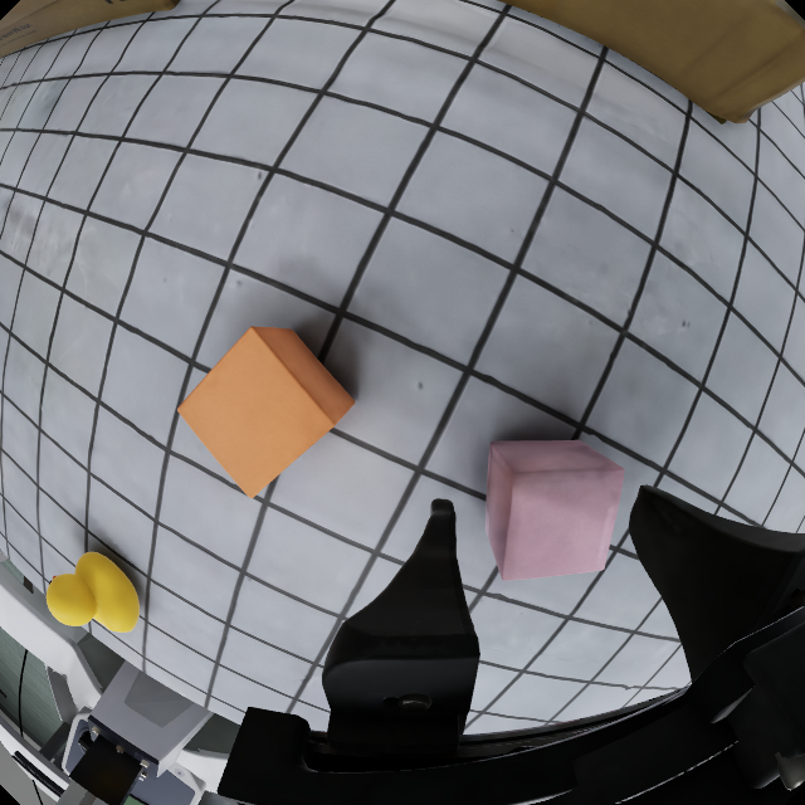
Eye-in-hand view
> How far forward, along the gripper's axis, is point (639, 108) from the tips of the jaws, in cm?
For the fingertips to be even with point (639, 108), the arm must advance 4 cm.
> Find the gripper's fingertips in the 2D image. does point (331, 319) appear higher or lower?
In the 2D image, point (331, 319) appears higher than the gripper's fingertips.
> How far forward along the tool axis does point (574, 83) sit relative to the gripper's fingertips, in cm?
Point (574, 83) lies ahead of the gripper tips, along the gripper axis, by 4 cm.
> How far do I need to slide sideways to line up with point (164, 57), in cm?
Centering the tool tip on point (164, 57) calls for a sideways translation of 17 cm left.
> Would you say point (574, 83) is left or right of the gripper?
To grasp point (574, 83), the jaws have to slide right.
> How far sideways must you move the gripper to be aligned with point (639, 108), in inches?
Measured sideways from the fingers, the position of point (639, 108) is 2 in right.
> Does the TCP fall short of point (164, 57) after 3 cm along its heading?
Yes.
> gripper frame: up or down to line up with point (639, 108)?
In the gripper's frame, the vertical direction toward point (639, 108) is up.
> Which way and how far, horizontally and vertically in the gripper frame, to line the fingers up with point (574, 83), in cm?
The sideways and vertical offset from the gripper's axis to point (574, 83) is 2 cm right and 16 cm up.
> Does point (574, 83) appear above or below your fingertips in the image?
Point (574, 83) appears above the fingertips in the image.
